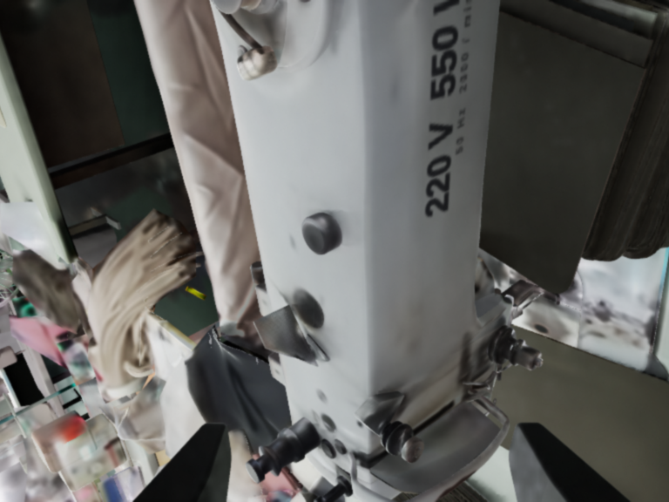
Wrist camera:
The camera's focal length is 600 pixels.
Comparing the dark flat sheet located at x=543, y=18 with pixel x=232, y=1, the object at greater depth is the dark flat sheet located at x=543, y=18.
When pixel x=586, y=57 and pixel x=296, y=60 are compared by distance to the camera, the closer is pixel x=296, y=60.
The vector from pixel x=626, y=410 to the dark flat sheet located at x=543, y=18 has a length of 30 centimeters.
Pixel x=256, y=464 and pixel x=521, y=461 differ in depth, and the closer of them is pixel x=521, y=461.
Pixel x=502, y=123 and pixel x=626, y=410 differ in depth, and the closer of them is pixel x=502, y=123.
Taking depth into account, pixel x=232, y=1 and pixel x=256, y=464 are 24 centimeters apart.
